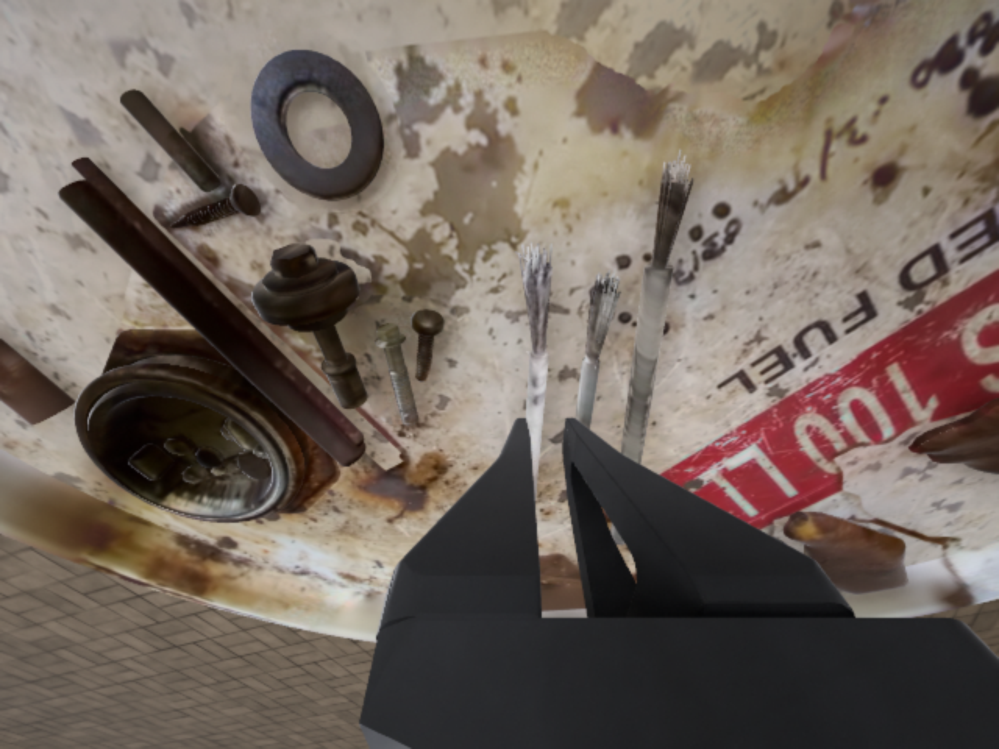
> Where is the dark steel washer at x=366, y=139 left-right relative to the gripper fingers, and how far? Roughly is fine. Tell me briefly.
5 cm left or so.
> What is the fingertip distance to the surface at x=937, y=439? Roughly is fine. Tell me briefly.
14 cm from the fingertips.
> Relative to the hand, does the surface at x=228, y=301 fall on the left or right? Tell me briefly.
Hmm, left.
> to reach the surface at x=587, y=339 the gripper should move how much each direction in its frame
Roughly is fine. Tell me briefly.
Approximately 1 cm right, 3 cm up and 1 cm forward.
